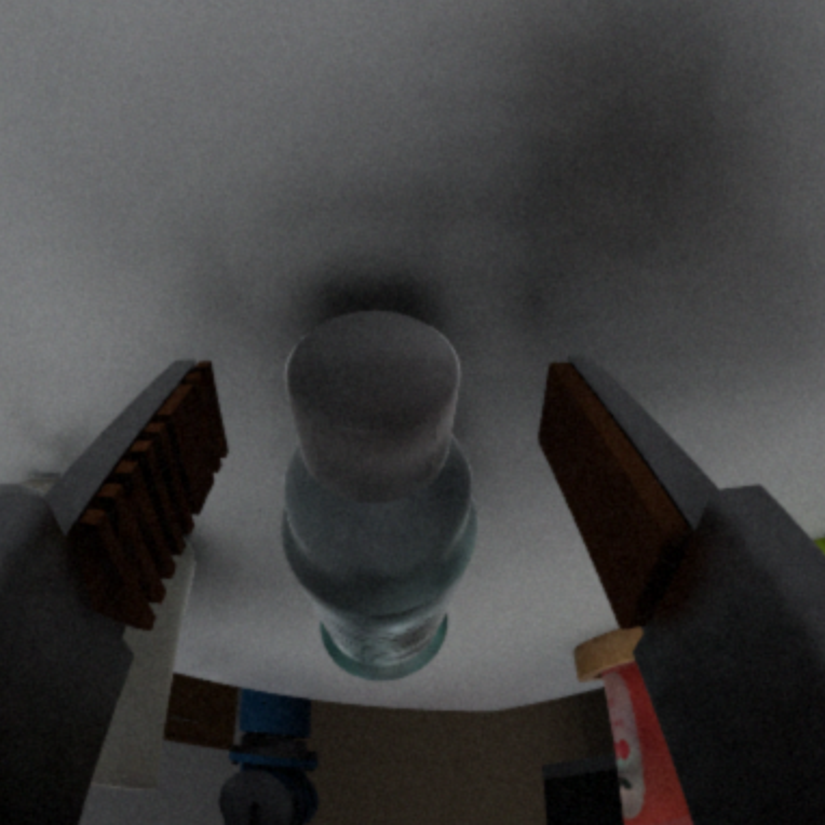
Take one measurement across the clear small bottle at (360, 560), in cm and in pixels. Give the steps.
Actual size ~ 3.9 cm
Endpoints: (289, 564), (472, 554)
Size in pixels = sqrt((472 - 289)**2 + (564 - 554)**2) = 183 px
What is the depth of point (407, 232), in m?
0.077
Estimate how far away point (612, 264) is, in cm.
8.1
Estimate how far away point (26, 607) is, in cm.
2.9
